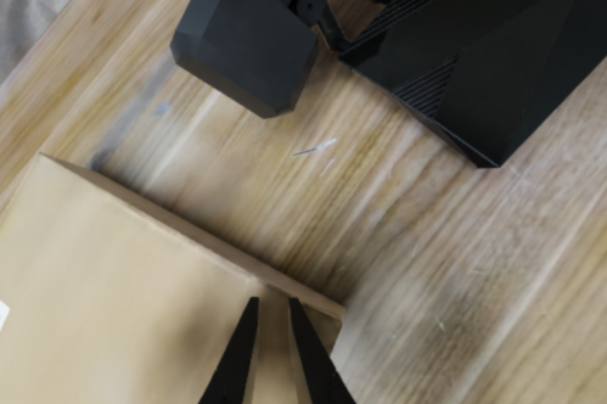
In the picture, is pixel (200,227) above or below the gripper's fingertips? In the picture, pixel (200,227) is above the gripper's fingertips.
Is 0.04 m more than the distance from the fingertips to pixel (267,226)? nope
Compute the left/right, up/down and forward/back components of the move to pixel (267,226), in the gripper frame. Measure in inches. Shift 0.1 in left, 1.2 in down and 3.6 in forward.
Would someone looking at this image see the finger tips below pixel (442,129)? Yep.
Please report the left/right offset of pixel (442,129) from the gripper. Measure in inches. 4.4 in right to line up with pixel (442,129).
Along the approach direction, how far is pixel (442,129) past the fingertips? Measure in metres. Around 0.091 m to go.
